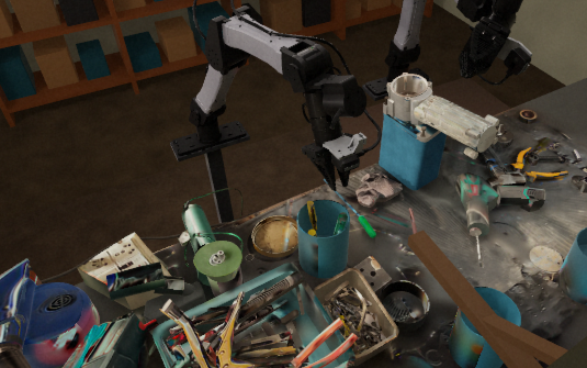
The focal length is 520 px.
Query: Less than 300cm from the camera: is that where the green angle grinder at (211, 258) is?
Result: yes
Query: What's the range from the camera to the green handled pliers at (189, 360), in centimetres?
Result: around 90.5cm
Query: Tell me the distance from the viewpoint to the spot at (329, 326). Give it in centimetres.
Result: around 93.3cm
